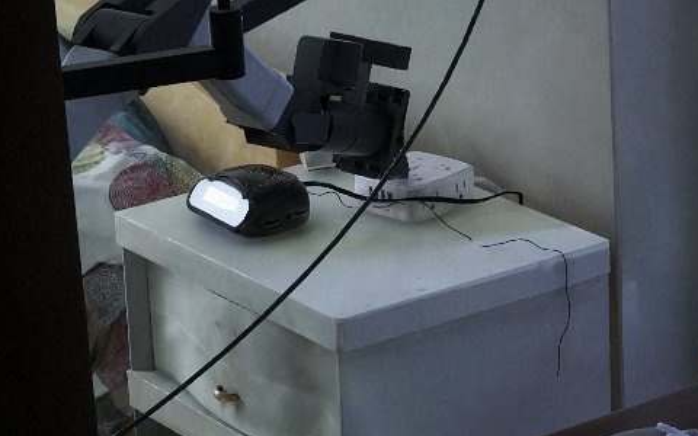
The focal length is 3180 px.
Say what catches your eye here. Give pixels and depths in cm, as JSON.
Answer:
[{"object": "black alarm clock", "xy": [240, 194], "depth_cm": 349.4}]

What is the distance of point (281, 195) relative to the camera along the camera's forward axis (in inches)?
137.23

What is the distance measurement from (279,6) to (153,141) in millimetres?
1601

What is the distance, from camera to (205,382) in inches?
138.65

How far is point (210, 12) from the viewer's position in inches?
91.42

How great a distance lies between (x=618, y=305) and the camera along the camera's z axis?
3523 millimetres

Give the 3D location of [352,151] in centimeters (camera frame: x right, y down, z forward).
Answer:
(0.4, -7.1, 339.4)

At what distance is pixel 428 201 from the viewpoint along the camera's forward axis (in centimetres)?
348.9

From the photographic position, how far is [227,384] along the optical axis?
3472 millimetres

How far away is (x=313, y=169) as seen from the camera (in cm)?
370.2

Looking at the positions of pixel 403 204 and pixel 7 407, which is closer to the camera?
pixel 7 407

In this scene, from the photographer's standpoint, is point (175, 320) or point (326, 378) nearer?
point (326, 378)

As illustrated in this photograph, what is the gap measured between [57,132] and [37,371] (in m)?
0.141

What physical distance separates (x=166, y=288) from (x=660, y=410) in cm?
98.8

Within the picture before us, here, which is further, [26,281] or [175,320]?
[175,320]

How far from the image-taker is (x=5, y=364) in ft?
5.939

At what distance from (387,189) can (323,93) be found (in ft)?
0.739

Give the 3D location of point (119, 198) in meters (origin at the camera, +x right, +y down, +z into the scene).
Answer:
(-0.272, -0.023, 3.765)
